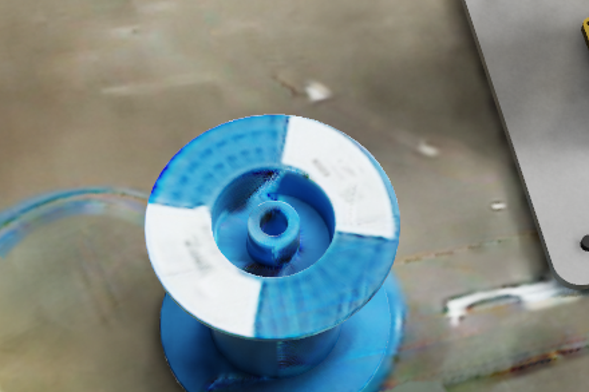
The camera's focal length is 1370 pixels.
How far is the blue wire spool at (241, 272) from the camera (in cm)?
120.1
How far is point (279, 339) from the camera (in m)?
1.185
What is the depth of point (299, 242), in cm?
125.8
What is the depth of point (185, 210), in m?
1.225
